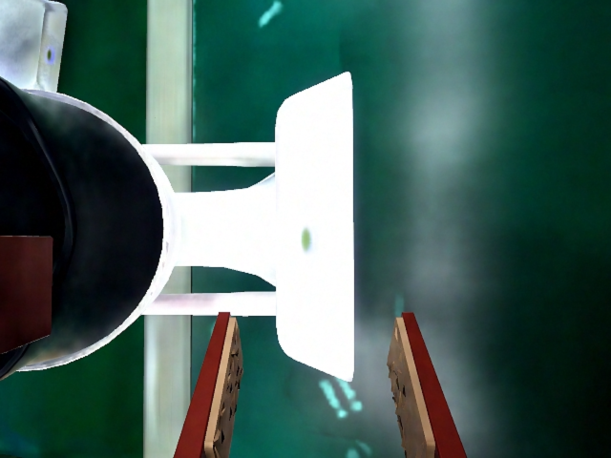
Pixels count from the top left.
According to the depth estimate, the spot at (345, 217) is 113 mm from the camera.
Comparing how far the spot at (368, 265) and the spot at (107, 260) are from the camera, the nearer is the spot at (107, 260).
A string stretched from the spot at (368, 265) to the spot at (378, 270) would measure 7 mm.
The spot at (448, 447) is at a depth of 90 mm.
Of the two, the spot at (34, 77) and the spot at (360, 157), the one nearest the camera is the spot at (360, 157).
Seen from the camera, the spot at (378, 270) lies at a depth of 268 mm.
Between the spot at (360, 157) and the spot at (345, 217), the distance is 169 mm.
